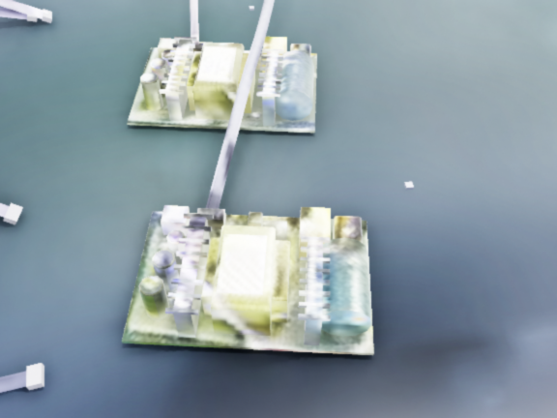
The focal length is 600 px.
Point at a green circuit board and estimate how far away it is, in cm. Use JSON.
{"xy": [220, 282], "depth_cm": 24.2}
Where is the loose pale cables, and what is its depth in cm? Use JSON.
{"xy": [14, 213], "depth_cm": 29.5}
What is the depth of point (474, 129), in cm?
34.1
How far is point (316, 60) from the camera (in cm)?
37.4
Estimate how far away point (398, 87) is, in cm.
36.4
